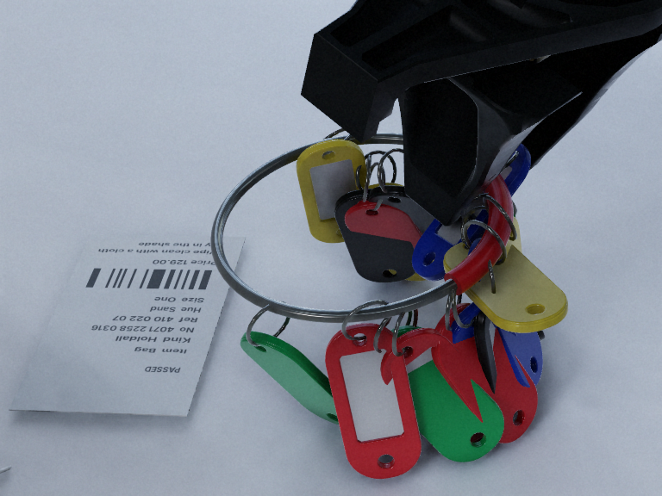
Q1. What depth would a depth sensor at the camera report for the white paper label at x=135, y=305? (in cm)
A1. 49.8

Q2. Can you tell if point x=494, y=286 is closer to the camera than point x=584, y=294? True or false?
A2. true

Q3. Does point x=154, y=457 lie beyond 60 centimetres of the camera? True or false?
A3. false

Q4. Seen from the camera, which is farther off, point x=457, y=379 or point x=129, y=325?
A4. point x=129, y=325

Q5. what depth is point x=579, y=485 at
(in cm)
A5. 41.9

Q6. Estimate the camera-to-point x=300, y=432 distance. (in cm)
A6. 44.6

